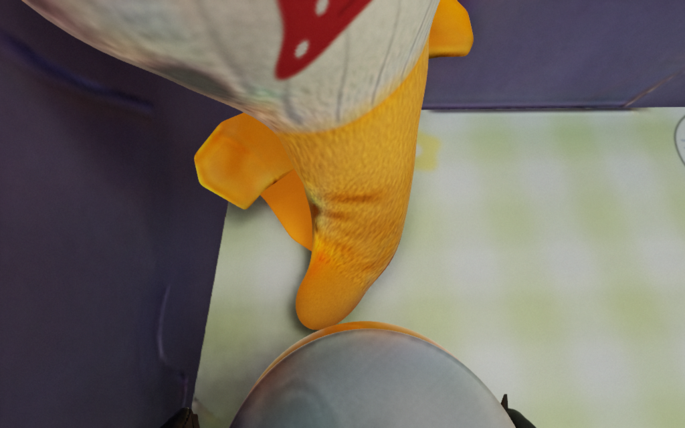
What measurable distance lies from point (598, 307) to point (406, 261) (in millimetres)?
87

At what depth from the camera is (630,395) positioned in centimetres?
14.1

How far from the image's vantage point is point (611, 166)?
18.3 cm

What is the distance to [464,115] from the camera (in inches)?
7.84

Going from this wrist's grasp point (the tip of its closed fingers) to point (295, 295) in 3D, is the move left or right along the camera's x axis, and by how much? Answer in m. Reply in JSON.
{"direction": "left", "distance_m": 0.023}

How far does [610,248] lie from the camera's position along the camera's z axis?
16.6 cm

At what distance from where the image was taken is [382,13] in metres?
0.08

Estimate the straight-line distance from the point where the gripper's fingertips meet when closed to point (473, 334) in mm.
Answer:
84

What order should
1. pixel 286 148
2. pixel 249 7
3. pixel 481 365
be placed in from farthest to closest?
pixel 481 365 → pixel 286 148 → pixel 249 7

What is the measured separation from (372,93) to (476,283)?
0.10m

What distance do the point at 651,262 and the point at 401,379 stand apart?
0.17 m

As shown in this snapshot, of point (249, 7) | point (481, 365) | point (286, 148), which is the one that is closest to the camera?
point (249, 7)

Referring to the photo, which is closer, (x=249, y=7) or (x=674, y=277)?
(x=249, y=7)

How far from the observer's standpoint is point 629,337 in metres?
0.15

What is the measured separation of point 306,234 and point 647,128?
0.645ft

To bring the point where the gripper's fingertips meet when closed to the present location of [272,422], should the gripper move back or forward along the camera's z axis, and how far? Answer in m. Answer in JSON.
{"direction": "back", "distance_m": 0.028}

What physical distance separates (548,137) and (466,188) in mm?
59

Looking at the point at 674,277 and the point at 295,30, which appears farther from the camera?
the point at 674,277

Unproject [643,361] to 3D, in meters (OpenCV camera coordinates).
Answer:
(0.127, 0.062, 0.146)

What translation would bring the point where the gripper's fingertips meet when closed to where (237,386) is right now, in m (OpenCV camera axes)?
(-0.046, 0.018, 0.056)

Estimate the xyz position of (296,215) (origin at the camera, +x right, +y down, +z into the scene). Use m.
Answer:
(-0.023, 0.001, 0.175)

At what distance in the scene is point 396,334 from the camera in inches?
2.69

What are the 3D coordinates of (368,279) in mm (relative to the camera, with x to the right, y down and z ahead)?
(11, 28, 148)

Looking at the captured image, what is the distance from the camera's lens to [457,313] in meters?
0.16

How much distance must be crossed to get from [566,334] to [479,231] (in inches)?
2.24

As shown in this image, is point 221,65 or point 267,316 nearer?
point 221,65

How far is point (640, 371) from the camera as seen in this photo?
145 mm
